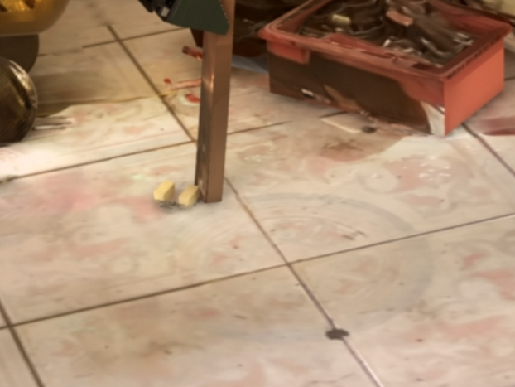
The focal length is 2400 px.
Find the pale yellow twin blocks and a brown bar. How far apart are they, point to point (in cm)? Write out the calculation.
Pale yellow twin blocks: pixel (163, 195), depth ≈ 265.8 cm
Brown bar: pixel (222, 76), depth ≈ 260.0 cm
Offset across the image ≈ 14.7 cm
Depth offset = 265.8 − 260.0 = 5.8 cm
Distance = √(offset across the image² + depth offset²) = √(14.7² + 5.8²) = 15.8 cm
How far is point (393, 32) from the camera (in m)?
2.850
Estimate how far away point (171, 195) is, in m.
2.676
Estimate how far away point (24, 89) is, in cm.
279.0
